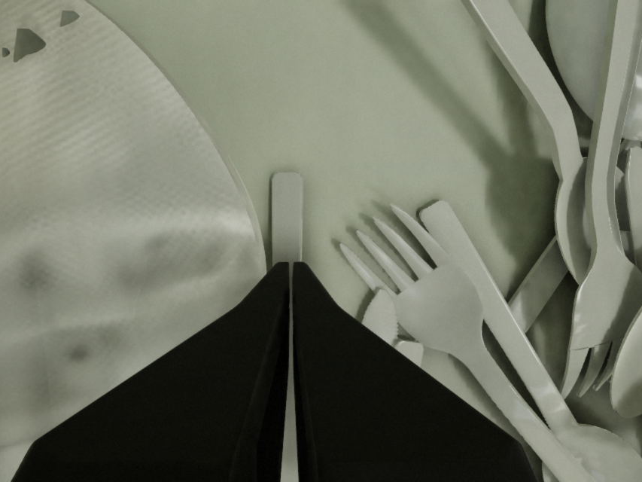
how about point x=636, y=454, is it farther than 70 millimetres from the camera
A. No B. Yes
B
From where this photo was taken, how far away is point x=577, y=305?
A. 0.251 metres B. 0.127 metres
B
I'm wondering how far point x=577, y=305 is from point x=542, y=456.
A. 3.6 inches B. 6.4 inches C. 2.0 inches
C
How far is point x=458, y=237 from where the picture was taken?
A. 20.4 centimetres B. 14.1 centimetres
B
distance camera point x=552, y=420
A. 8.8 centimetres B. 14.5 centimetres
B
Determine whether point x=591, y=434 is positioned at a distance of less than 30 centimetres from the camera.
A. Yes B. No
A
